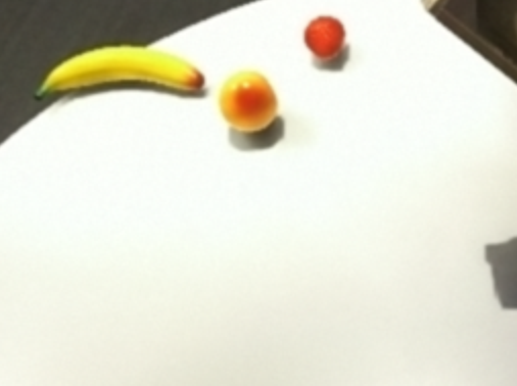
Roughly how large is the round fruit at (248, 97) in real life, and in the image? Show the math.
Physical size: about 5.6 cm
Edge pixels: (248, 71), (248, 130)
Size in the image = 130 - 71 = 59 px
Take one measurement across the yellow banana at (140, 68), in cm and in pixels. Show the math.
Physical size: about 15.9 cm
Edge pixels: (51, 75), (193, 65)
Size in the image = sqrt((193 - 51)^2 + (75 - 65)^2) = 142 px
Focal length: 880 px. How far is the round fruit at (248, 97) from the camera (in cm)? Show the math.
Distance from the camera = focal length * physical size / size in the image = 880 * 5.6 / 59 = 83.5 cm
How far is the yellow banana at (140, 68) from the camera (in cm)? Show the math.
Distance from the camera = focal length * physical size / size in the image = 880 * 15.9 / 142 = 98.5 cm
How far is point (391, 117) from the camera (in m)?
0.863
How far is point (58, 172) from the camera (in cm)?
87.2
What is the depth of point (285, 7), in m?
1.031
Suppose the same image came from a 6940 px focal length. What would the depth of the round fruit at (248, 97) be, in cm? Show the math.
Distance from the camera = focal length * physical size / size in the image = 6940 * 5.6 / 59 = 658.7 cm
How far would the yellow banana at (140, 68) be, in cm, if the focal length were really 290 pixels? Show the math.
Distance from the camera = focal length * physical size / size in the image = 290 * 15.9 / 142 = 32.5 cm
